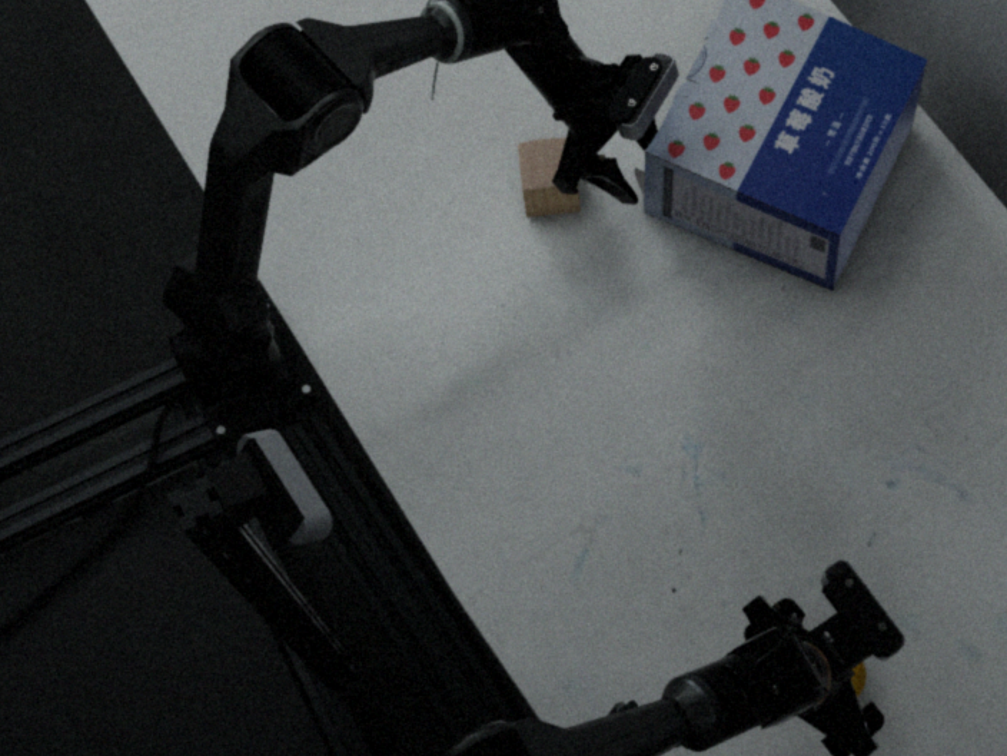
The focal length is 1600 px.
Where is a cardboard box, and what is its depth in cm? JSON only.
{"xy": [810, 165], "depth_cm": 160.6}
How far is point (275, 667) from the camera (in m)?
1.573
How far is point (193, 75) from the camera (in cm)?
178.1
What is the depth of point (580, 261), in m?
1.708
